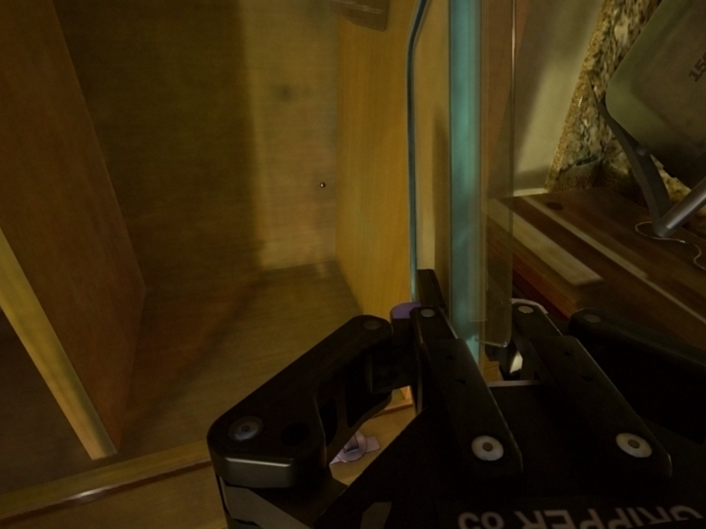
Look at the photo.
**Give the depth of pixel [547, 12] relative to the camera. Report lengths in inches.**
About 21.9 in.

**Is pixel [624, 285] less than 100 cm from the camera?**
Yes.

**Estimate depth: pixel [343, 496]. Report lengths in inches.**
About 2.8 in.

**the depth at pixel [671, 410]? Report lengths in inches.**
About 4.0 in.

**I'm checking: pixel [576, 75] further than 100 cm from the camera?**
No.

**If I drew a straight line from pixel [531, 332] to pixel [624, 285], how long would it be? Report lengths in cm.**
About 43.9 cm.

